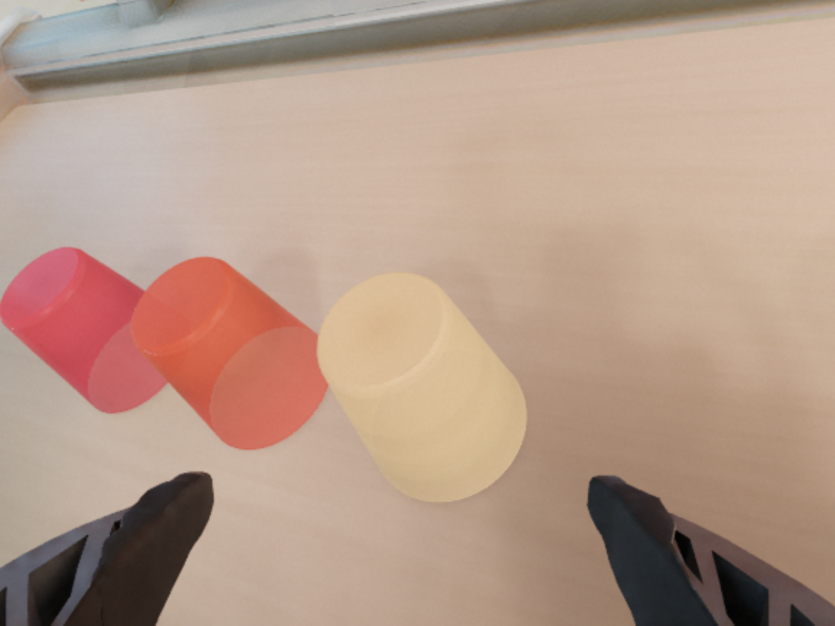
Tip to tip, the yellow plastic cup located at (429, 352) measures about 10.2 cm.
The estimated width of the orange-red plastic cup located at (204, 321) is 6.3 cm.
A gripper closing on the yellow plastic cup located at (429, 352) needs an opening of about 6.3 cm.
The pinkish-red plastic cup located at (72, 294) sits 32.7 cm from the camera.
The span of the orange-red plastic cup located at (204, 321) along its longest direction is 10.3 cm.
